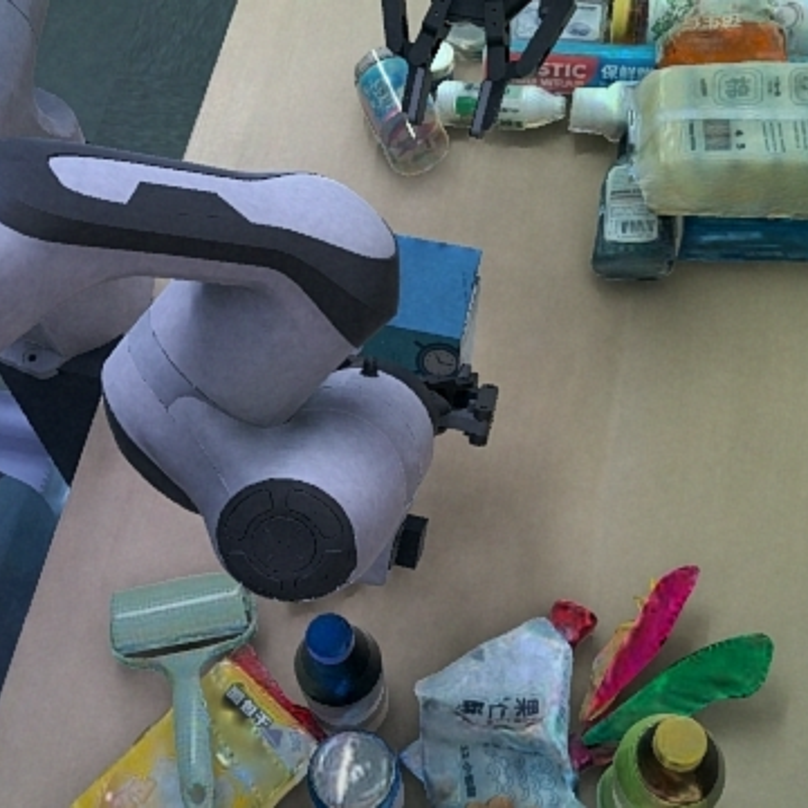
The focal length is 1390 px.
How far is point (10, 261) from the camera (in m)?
0.56
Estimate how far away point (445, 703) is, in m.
0.99
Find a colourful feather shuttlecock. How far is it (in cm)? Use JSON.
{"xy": [732, 669], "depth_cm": 98.1}
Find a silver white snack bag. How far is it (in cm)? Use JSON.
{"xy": [494, 708], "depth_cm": 97.9}
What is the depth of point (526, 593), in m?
1.07
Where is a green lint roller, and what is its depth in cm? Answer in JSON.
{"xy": [203, 607], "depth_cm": 105.3}
